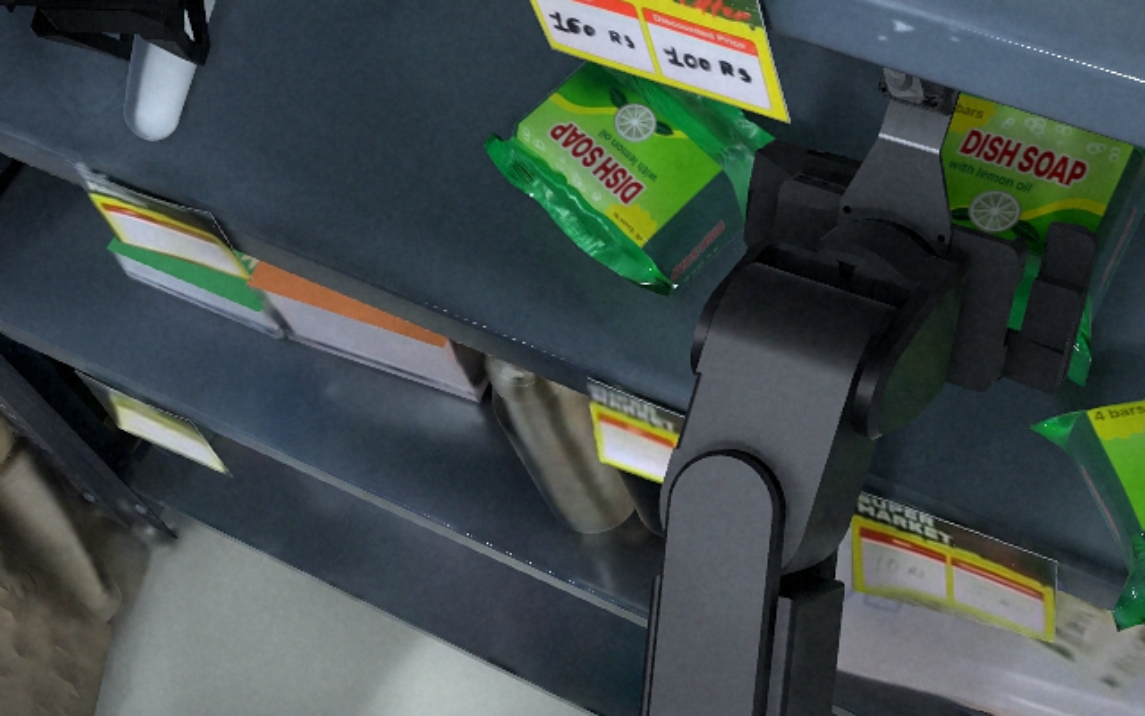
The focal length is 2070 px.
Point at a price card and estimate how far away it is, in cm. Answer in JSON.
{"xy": [915, 554], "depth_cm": 99.0}
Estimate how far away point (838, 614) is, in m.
0.787
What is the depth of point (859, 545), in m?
1.006
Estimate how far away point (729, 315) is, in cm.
75.2
